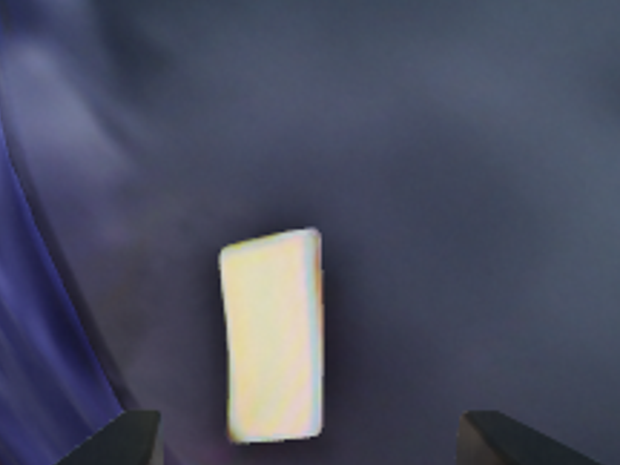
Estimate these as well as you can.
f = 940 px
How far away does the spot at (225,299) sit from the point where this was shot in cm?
15.2

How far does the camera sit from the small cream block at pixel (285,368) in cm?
15.2

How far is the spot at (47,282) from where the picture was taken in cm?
15.6

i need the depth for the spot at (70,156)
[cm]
15.4

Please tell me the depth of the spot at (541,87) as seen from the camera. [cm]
16.3

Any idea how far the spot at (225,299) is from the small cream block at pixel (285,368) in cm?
1.5

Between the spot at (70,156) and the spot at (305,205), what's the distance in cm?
4.1

